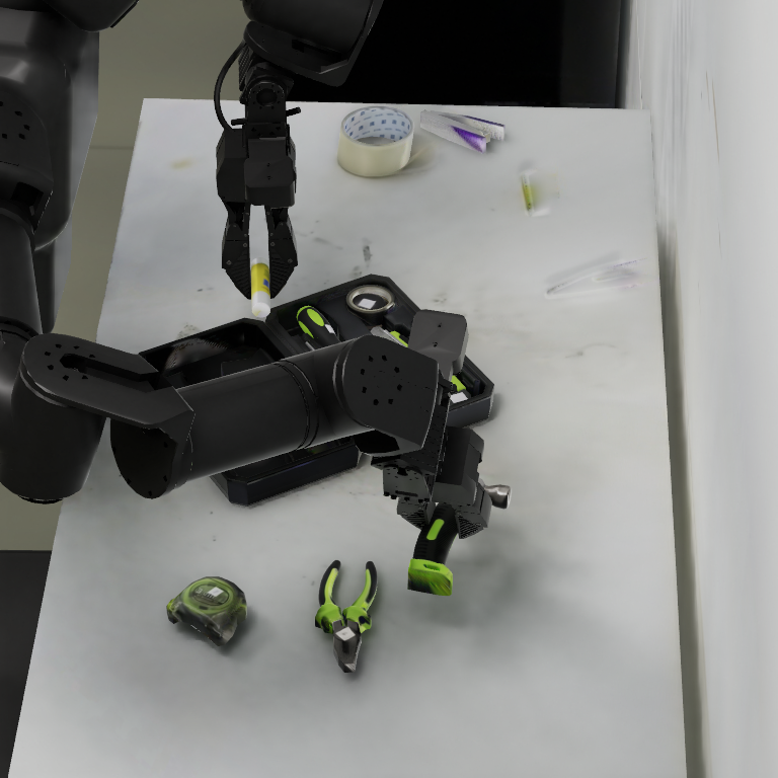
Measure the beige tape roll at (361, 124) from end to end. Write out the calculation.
Actual size: about 8.4 cm
Endpoints: (339, 135), (411, 145)
Apparent size = sqrt((411 - 339)^2 + (145 - 135)^2) = 73 px
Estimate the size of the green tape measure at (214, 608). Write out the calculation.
Actual size: about 6.4 cm
Endpoints: (181, 591), (240, 622)
Apparent size = sqrt((240 - 181)^2 + (622 - 591)^2) = 67 px
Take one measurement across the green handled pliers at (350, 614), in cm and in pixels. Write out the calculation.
Actual size: about 5.0 cm
Endpoints: (318, 610), (370, 618)
Apparent size = sqrt((370 - 318)^2 + (618 - 610)^2) = 53 px
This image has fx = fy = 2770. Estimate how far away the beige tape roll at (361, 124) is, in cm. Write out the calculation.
Distance = focal length * actual size / apparent size = 2770 * 8.4 / 73 = 318.7 cm
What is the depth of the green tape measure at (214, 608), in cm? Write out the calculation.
Distance = focal length * actual size / apparent size = 2770 * 6.4 / 67 = 264.6 cm
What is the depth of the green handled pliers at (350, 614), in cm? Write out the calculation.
Distance = focal length * actual size / apparent size = 2770 * 5.0 / 53 = 261.3 cm
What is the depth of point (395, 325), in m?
2.94
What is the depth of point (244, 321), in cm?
293.9
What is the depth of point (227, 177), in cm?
277.6
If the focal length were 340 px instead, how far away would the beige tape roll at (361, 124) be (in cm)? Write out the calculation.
Distance = focal length * actual size / apparent size = 340 * 8.4 / 73 = 39.1 cm
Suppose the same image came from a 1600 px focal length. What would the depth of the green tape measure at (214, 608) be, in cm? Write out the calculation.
Distance = focal length * actual size / apparent size = 1600 * 6.4 / 67 = 152.8 cm
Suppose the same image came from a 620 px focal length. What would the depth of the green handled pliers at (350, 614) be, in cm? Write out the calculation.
Distance = focal length * actual size / apparent size = 620 * 5.0 / 53 = 58.5 cm
